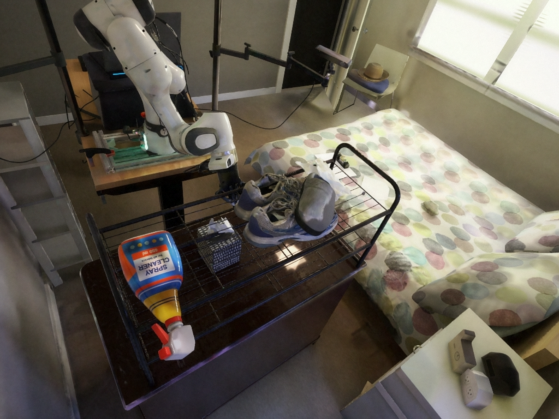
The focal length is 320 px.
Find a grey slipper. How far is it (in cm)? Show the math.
Location: (314, 189)
Opposite edges: (299, 200), (333, 209)
Apparent span = √((333 − 299)² + (209 − 200)²) = 35 px
True span ≈ 9.3 cm
Distance from the camera = focal length × true span / apparent span = 320 × 9.3 / 35 = 85.0 cm
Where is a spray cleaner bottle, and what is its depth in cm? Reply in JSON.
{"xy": [155, 254], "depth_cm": 67.8}
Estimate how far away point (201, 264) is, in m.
1.123
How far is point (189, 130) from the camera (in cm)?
97.5
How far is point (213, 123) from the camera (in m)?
1.009
